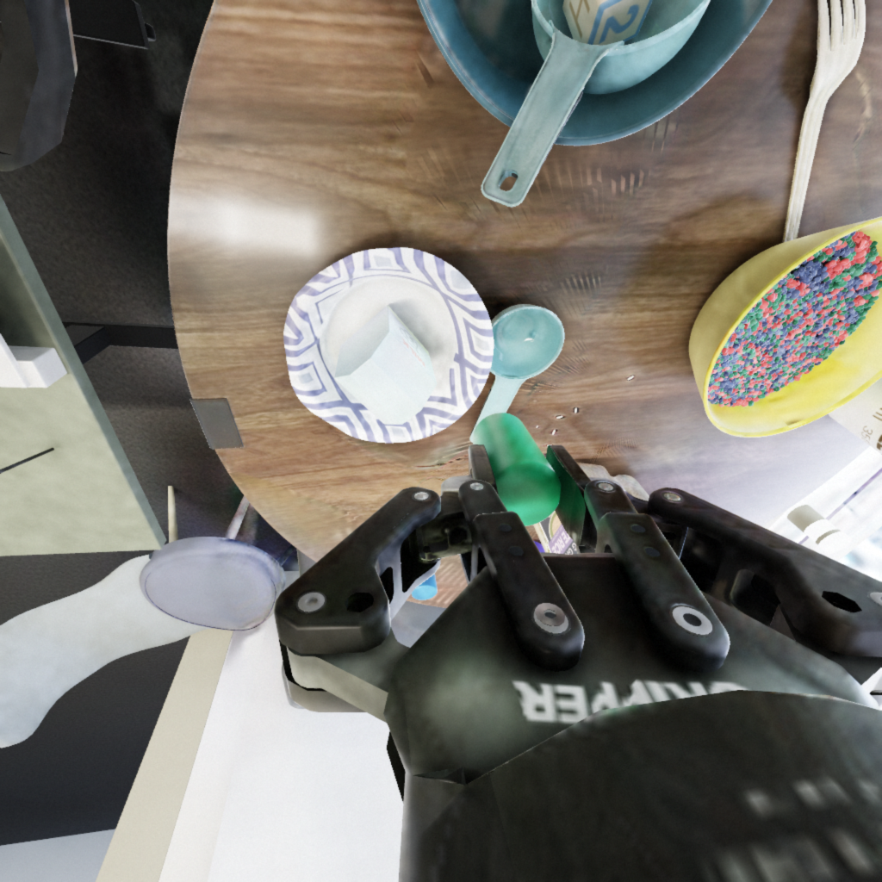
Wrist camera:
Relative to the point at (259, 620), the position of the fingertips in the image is higher.
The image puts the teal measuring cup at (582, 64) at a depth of 166 millimetres.
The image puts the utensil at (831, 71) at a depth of 226 millimetres.
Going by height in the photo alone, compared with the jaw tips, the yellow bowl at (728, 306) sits higher.
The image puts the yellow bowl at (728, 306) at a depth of 278 millimetres.
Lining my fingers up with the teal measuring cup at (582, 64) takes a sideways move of 30 millimetres to the right.
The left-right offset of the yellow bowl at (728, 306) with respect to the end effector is 179 millimetres to the right.
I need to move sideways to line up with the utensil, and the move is 202 millimetres to the right.
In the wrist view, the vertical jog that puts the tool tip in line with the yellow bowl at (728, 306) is 63 millimetres up.
